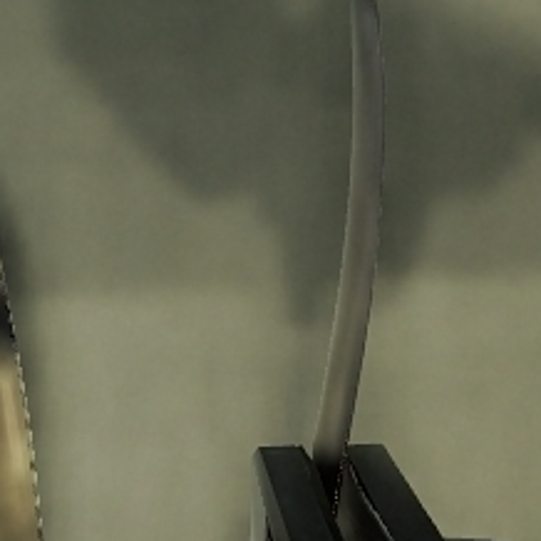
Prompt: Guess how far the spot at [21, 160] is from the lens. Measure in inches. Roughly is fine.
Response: 7

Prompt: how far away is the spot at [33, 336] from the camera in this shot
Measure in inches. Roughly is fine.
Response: 8

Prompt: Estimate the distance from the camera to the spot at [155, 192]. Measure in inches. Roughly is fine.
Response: 8

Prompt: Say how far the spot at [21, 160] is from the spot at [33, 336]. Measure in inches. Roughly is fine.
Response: 1

